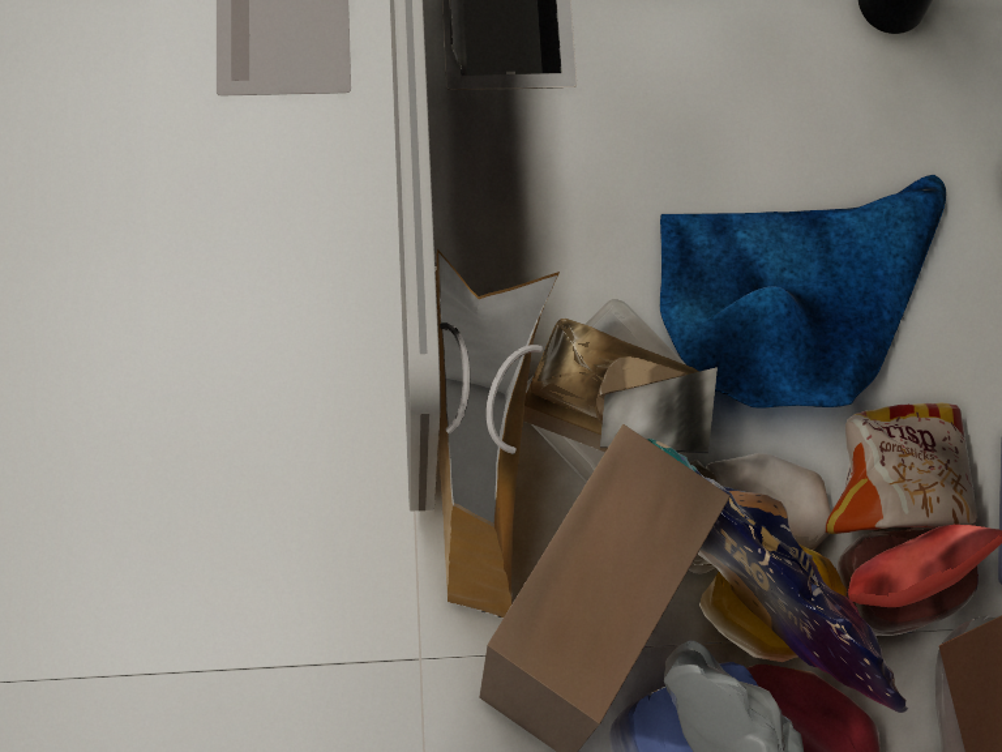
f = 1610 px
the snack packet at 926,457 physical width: 9.9 cm
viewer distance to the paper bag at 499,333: 119.8 cm
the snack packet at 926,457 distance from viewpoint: 130.2 cm
